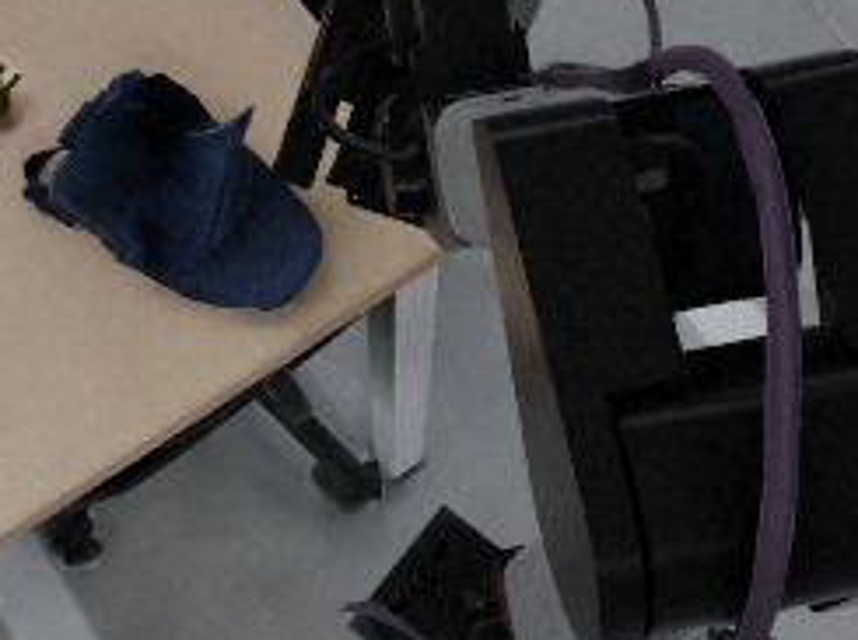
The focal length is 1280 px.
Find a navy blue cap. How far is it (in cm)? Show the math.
Position in the image: (253, 253)
Edge pixels: (70, 120), (321, 257)
Size in pixels = √((321 − 70)² + (257 − 120)²) = 286 px
Physical size ≈ 21.3 cm
Distance = focal length × physical size / size in pixels = 1280 × 21.3 / 286 = 95.3 cm
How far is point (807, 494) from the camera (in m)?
0.27
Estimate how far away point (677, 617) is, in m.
0.27
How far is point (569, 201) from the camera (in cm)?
28.2
